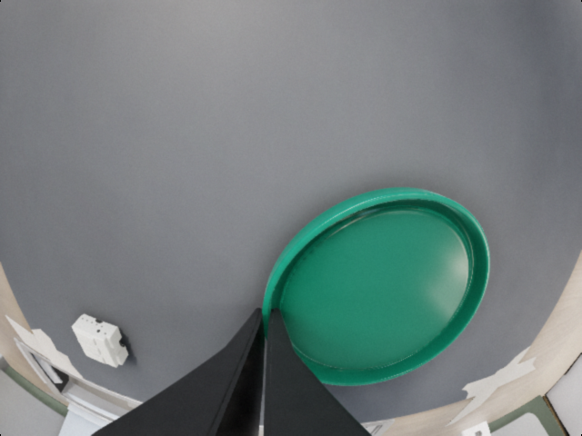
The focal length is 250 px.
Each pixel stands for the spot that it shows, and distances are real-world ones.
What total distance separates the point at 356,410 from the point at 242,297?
4.50 inches

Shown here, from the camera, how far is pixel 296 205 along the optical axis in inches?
2.95

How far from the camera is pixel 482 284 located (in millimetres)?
79

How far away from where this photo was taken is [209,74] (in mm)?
61

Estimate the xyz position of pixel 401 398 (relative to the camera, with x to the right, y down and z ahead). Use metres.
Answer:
(0.070, 0.115, 0.119)

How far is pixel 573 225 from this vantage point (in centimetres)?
8.1

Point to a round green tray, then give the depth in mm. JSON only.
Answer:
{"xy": [412, 279], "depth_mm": 81}

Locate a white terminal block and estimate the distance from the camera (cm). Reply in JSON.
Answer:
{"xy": [103, 334], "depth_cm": 8.6}

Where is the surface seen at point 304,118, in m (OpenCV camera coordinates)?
(0.004, -0.028, 0.066)

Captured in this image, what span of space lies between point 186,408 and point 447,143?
0.320 ft

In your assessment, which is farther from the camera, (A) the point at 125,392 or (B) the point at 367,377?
(A) the point at 125,392

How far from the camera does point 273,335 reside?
6.3 centimetres

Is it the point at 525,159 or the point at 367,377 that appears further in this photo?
the point at 367,377

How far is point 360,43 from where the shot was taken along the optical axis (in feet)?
0.191

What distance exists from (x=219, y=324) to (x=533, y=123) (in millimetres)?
156

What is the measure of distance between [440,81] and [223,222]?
3.30 inches

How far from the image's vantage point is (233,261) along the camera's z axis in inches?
3.20

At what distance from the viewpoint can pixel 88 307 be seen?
0.091 meters

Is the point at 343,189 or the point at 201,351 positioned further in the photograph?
the point at 201,351
